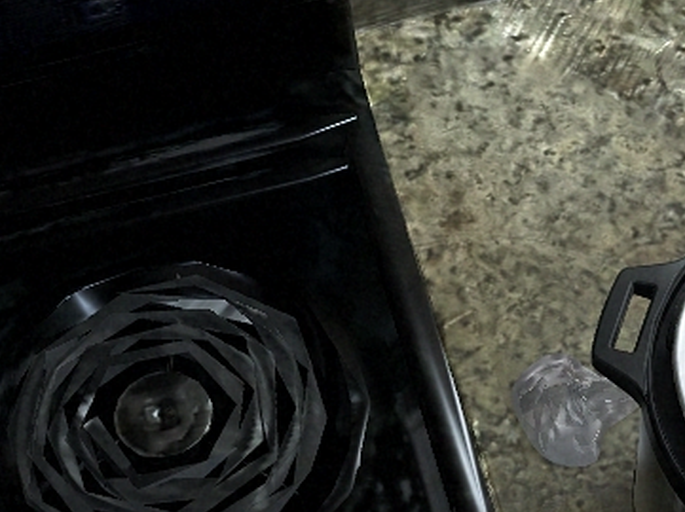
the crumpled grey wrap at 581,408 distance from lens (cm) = 135
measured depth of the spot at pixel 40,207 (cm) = 141
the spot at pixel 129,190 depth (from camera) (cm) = 141
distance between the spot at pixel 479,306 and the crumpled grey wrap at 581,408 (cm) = 11
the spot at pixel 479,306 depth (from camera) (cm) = 142
